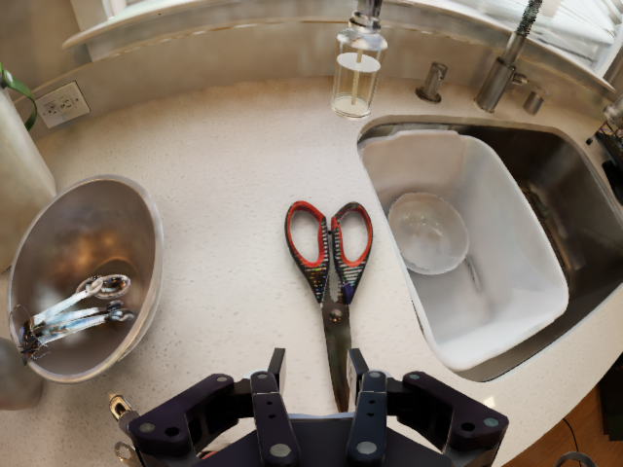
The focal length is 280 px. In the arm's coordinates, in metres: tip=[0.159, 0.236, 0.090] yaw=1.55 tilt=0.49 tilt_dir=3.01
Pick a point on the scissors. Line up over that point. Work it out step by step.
Scissors: at (335, 318)
Spot straight below the gripper: (310, 364)
Offset right in the picture ≈ 0.021 m
Offset up in the picture ≈ 0.040 m
Picture right, in the arm's axes = (cos(yaw), sin(yaw)) = (cos(1.55), sin(1.55)) = (0.021, 1.000)
Picture up, in the arm's axes = (-sin(yaw), cos(yaw)) = (-1.000, 0.021)
Move = offset right × picture right + offset up × picture up = 0.021 × (0.021, 1.000) + 0.040 × (-1.000, 0.021) = (-0.040, 0.022) m
New position = tip + move = (0.159, 0.236) + (-0.040, 0.022) = (0.119, 0.258) m
Length of the move = √((-0.040)² + 0.022²) = 0.046 m
Lined up before moving (within 0.02 m)? 0.046 ≥ 0.02, so no
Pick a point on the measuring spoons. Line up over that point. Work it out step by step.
Measuring spoons: at (96, 283)
Spot straight below the gripper: (310, 364)
Offset right in the picture ≈ -0.224 m
Offset up in the picture ≈ 0.054 m
Picture right, in the arm's axes = (cos(yaw), sin(yaw)) = (cos(1.55), sin(1.55)) = (0.021, 1.000)
Picture up, in the arm's axes = (-sin(yaw), cos(yaw)) = (-1.000, 0.021)
Move = offset right × picture right + offset up × picture up = -0.224 × (0.021, 1.000) + 0.054 × (-1.000, 0.021) = (-0.059, -0.223) m
New position = tip + move = (0.159, 0.236) + (-0.059, -0.223) = (0.100, 0.013) m
Length of the move = √((-0.059)² + (-0.223)²) = 0.231 m
Lined up before moving (within 0.02 m)? 0.231 ≥ 0.02, so no
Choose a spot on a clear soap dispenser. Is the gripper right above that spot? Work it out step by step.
Clear soap dispenser: at (348, 102)
Spot straight below the gripper: (310, 364)
Offset right in the picture ≈ 0.048 m
Offset up in the picture ≈ 0.326 m
Picture right, in the arm's axes = (cos(yaw), sin(yaw)) = (cos(1.55), sin(1.55)) = (0.021, 1.000)
Picture up, in the arm's axes = (-sin(yaw), cos(yaw)) = (-1.000, 0.021)
Move = offset right × picture right + offset up × picture up = 0.048 × (0.021, 1.000) + 0.326 × (-1.000, 0.021) = (-0.325, 0.055) m
New position = tip + move = (0.159, 0.236) + (-0.325, 0.055) = (-0.166, 0.291) m
Length of the move = √((-0.325)² + 0.055²) = 0.330 m
Lined up (within 0.02 m)? 0.330 ≥ 0.02, so no
